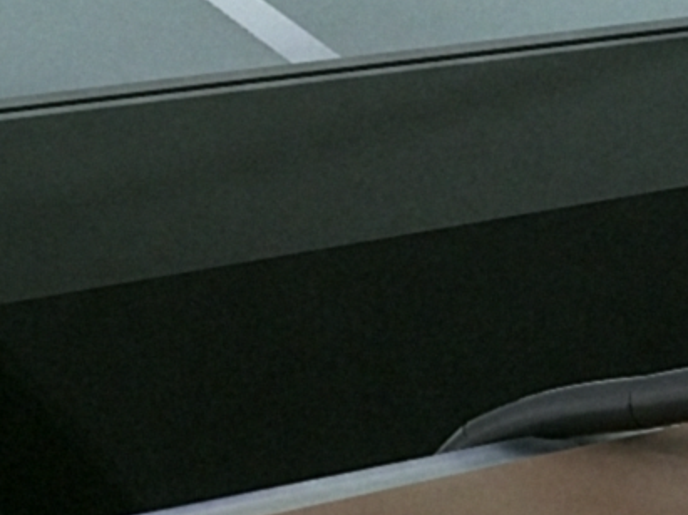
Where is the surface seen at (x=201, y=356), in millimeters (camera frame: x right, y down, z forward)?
(-73, 51, 1809)

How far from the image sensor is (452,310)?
6.139ft

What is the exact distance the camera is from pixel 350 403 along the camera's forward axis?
69.45 inches

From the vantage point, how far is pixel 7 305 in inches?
73.25

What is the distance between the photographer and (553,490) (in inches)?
23.55

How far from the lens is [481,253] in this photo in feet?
6.370

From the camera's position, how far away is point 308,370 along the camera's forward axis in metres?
1.798

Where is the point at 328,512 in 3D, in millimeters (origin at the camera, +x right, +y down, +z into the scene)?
(-3, 43, 589)

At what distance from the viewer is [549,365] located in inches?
71.34

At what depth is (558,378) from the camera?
1.798 meters

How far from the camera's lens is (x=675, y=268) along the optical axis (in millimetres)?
1931

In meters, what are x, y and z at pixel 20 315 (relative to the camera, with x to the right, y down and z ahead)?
(-0.169, 0.030, 1.849)
